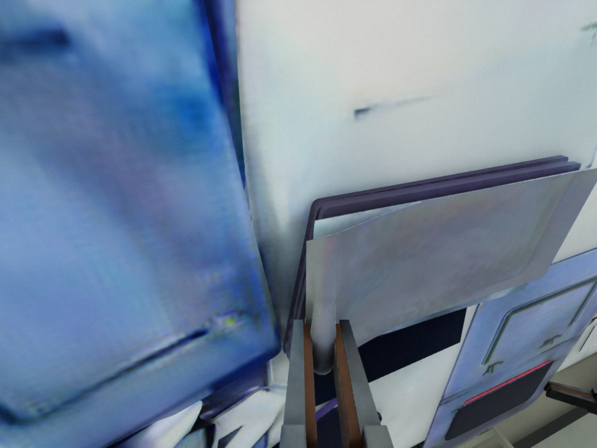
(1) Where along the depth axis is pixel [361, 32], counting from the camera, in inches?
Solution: 4.4 inches
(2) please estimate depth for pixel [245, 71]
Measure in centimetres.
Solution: 10.5 centimetres
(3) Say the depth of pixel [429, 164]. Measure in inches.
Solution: 6.1 inches
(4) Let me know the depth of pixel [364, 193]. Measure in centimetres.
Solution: 14.4 centimetres
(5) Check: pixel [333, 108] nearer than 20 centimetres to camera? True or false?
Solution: true
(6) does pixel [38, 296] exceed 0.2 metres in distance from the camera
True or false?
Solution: false
